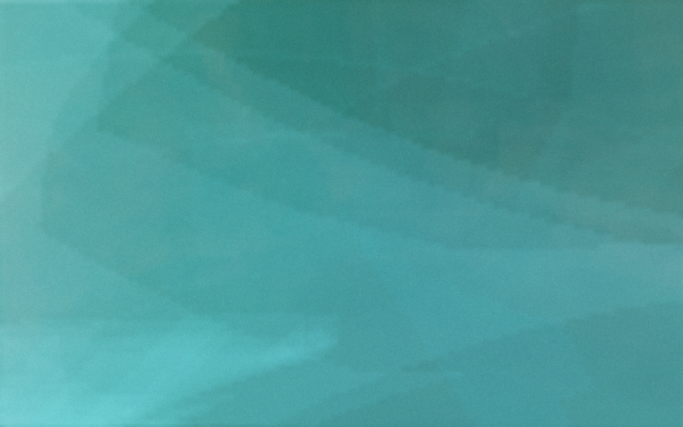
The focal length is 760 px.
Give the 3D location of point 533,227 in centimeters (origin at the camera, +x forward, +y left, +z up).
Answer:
(6.4, -1.6, -0.1)

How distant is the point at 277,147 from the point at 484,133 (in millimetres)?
17

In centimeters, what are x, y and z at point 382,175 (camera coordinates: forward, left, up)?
(6.2, -0.3, 0.3)

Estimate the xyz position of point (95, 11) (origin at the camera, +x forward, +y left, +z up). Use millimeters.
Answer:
(56, 18, 15)

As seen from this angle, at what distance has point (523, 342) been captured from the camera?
7.0 centimetres

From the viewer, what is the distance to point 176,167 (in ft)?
0.201

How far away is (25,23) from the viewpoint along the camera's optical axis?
0.184ft

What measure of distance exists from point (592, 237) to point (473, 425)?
2.3 cm

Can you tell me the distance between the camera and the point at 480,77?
58 mm

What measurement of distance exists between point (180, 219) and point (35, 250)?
0.013 meters

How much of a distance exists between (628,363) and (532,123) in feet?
0.088

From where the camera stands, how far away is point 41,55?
2.25 inches

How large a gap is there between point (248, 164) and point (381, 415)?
2.9 cm

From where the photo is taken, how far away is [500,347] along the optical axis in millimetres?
70

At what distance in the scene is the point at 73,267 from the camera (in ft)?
0.215

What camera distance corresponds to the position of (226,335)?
69mm

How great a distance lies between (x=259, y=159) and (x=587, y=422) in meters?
0.042

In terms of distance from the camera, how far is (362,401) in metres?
0.073
